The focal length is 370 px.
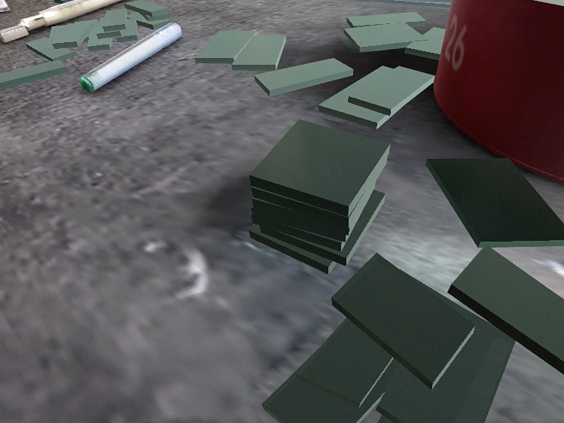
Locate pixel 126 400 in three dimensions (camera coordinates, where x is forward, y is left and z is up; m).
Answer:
(0.130, 0.054, -0.067)

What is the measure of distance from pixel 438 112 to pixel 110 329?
24.2cm

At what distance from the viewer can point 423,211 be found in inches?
7.36

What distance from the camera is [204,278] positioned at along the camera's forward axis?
6.60 inches

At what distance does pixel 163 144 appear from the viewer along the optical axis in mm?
258

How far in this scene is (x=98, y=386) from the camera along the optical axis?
13.5cm

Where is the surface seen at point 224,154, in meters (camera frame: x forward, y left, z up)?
(0.242, 0.036, 0.036)

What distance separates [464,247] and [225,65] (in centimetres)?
27.6

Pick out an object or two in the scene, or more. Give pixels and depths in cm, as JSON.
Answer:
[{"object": "marker pen", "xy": [99, 76], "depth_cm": 32.3}]

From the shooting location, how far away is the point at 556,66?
6.78 inches

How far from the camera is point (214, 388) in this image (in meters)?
0.13

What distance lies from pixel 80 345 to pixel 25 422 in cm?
2.9

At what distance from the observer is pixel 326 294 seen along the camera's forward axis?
6.07 inches

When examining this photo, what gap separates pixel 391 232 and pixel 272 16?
0.37 m

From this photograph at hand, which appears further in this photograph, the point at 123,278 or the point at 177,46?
the point at 177,46

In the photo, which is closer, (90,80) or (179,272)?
(179,272)

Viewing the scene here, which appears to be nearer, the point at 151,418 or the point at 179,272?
the point at 151,418

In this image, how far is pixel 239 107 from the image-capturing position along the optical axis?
11.40 inches
